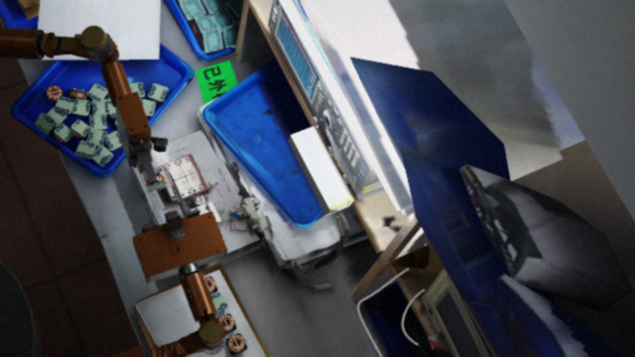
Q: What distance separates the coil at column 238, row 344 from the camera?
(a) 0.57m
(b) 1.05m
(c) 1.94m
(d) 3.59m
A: (c) 1.94m
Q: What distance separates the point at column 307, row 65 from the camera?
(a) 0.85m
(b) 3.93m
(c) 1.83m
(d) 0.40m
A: (c) 1.83m
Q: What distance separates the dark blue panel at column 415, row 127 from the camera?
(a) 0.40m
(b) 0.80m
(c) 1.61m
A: (c) 1.61m
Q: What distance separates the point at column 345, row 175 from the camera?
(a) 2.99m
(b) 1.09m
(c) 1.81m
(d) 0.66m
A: (c) 1.81m
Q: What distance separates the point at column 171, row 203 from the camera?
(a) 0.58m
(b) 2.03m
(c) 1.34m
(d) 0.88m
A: (b) 2.03m
